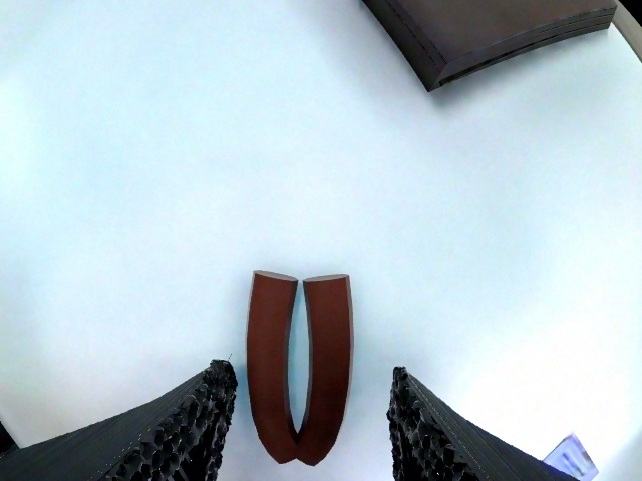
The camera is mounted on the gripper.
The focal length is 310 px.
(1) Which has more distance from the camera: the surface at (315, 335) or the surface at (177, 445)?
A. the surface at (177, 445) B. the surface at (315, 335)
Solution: B.
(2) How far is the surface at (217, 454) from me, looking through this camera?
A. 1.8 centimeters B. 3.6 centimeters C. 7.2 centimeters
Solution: C.
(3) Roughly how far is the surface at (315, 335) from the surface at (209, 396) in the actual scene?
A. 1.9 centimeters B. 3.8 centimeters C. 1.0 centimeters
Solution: B.
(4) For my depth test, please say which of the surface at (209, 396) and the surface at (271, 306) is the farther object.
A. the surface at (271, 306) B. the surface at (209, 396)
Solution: A.
